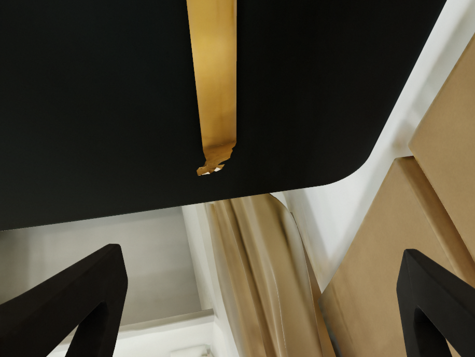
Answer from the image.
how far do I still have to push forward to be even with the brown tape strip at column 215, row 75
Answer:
37.0 cm
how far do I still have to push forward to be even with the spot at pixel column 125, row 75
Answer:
36.4 cm
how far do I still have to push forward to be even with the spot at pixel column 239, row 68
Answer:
40.2 cm
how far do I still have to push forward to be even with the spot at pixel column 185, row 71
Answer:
38.3 cm
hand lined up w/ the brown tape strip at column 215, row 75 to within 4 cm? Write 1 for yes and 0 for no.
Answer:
0
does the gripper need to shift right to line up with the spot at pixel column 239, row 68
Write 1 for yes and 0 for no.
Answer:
0
